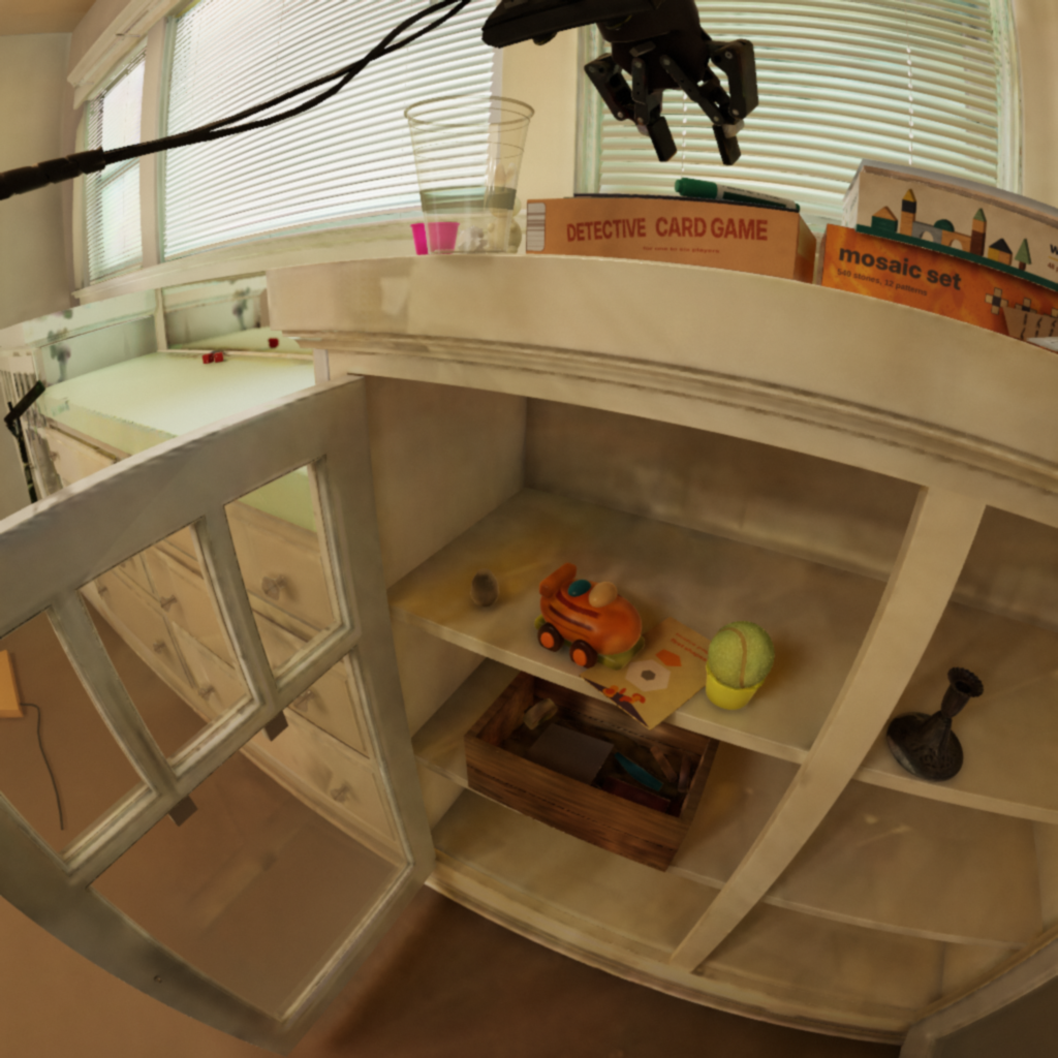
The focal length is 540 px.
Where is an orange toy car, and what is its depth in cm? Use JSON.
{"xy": [577, 611], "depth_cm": 54.2}
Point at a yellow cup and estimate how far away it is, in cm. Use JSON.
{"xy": [718, 693], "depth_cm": 47.8}
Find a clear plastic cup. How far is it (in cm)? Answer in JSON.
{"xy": [456, 154], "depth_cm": 28.2}
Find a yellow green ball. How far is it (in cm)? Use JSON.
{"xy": [738, 661], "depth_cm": 44.9}
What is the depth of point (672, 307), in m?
0.293
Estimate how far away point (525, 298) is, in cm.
33.4
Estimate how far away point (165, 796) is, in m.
0.334
